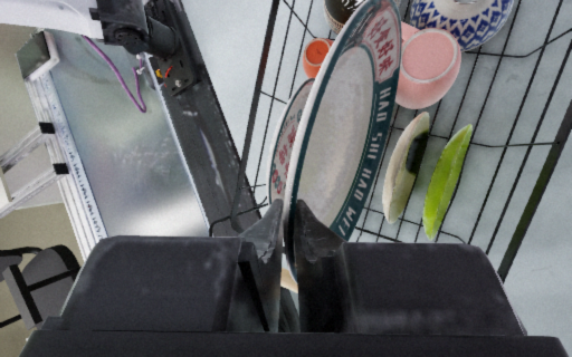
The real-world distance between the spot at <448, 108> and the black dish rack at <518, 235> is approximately 21.4 centimetres.
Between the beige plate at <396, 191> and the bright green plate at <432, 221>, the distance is 10.2 centimetres.
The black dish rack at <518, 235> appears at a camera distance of 24.4 centimetres.
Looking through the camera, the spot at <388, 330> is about 2.9 centimetres away.
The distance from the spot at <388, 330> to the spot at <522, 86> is 47.1 centimetres.
